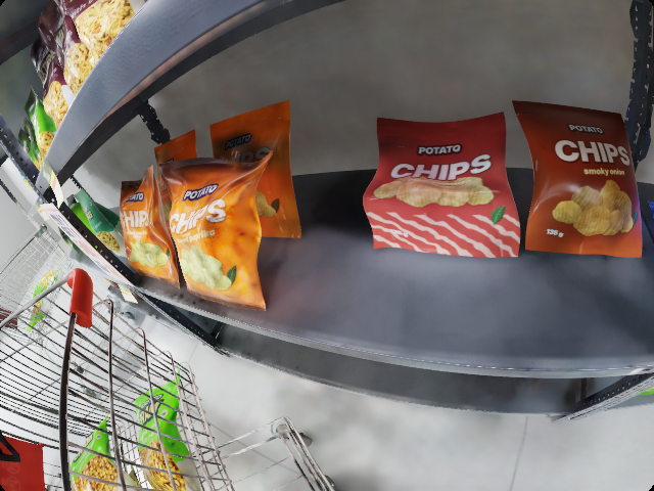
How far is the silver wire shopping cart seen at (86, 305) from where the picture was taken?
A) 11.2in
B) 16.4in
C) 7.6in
C) 7.6in
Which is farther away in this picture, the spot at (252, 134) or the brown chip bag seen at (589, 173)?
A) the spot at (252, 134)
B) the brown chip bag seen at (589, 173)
A) the spot at (252, 134)
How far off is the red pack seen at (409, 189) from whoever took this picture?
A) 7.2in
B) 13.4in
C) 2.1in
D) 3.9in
B) 13.4in
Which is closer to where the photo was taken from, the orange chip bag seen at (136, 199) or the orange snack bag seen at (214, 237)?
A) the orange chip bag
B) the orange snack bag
B) the orange snack bag
